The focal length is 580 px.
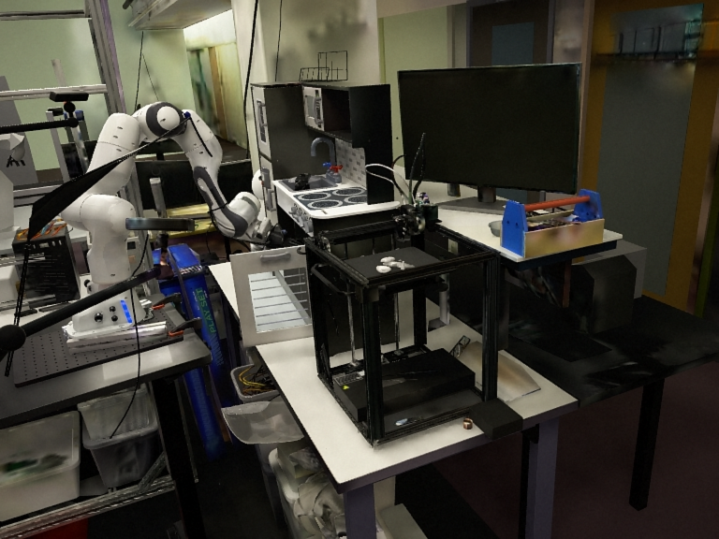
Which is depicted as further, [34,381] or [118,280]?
[118,280]

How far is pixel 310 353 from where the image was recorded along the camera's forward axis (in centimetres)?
206.6

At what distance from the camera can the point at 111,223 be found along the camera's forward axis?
5.186 feet

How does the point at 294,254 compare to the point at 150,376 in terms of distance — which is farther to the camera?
the point at 294,254

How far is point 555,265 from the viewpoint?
1.670m

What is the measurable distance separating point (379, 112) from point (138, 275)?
2.929 feet

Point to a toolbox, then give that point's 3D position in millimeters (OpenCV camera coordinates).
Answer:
(533, 238), at (436, -79, 1460)

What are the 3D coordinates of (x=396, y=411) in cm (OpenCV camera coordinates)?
(10.5, 40.3, 165.0)

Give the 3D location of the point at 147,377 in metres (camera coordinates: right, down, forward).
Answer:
(-0.572, 0.292, 1.568)

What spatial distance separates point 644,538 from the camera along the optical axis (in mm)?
2299

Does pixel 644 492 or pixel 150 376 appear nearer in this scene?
pixel 150 376

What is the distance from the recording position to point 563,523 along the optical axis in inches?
94.31

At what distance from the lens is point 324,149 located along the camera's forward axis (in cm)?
240.6

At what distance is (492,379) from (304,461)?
68.2cm

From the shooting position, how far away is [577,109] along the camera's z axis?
1.658 meters

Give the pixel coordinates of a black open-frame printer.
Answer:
(391, 421)

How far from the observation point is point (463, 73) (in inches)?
71.82

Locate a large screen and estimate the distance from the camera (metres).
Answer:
(537, 105), 1.722 metres

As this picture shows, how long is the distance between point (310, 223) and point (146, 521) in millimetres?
1613

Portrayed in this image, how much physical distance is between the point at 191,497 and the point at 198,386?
769 millimetres
